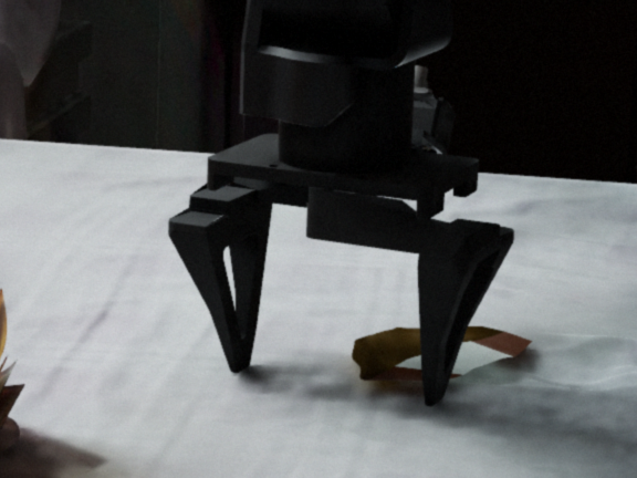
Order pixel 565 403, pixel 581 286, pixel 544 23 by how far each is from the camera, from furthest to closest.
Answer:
pixel 544 23
pixel 581 286
pixel 565 403

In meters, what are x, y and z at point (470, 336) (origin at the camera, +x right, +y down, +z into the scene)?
(0.071, 0.046, 0.997)

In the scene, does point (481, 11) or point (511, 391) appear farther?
point (481, 11)

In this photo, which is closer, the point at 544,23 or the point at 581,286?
the point at 581,286

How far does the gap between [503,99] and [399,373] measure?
175.9 centimetres

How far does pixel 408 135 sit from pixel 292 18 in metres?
0.070

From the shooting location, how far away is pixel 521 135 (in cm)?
268.0

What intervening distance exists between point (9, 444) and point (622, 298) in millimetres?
386

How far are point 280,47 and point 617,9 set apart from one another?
179.8cm

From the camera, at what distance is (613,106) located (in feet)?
8.712

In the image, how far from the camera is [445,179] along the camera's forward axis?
87.8cm

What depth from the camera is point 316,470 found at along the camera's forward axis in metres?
0.831

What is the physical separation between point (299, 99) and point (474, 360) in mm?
157

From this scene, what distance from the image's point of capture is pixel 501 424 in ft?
2.932

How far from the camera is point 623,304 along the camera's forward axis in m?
1.085

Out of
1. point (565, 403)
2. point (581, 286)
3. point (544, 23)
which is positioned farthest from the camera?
point (544, 23)

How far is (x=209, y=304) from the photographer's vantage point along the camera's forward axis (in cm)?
92.8

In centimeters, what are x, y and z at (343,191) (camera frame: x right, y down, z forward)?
(1.0, -1.9, 87.6)

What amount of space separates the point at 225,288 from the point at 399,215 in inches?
3.80

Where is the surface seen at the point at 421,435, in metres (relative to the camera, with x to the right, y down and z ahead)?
(0.042, 0.081, 0.877)

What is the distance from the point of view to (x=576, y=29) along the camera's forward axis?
103.91 inches

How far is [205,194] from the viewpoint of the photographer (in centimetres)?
93.4

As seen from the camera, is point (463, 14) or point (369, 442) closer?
point (369, 442)
